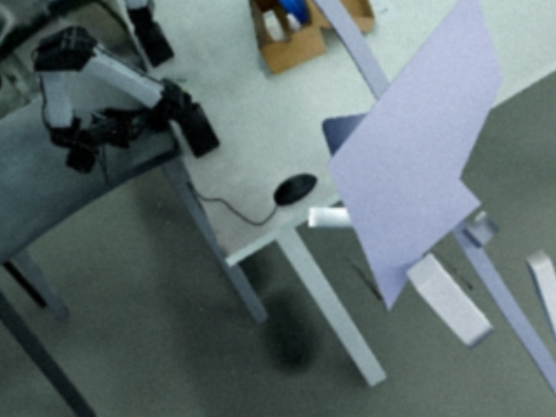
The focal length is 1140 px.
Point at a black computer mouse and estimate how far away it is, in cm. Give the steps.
Location: (300, 189)
Endpoints: (273, 199), (316, 178)
Span in the image = √((316 - 273)² + (199 - 178)²) = 48 px
Actual span ≈ 10.7 cm
Distance = focal length × actual span / span in the image = 1140 × 10.7 / 48 = 254.1 cm
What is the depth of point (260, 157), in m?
2.658
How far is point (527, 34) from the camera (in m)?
2.571
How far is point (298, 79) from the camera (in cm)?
280.5
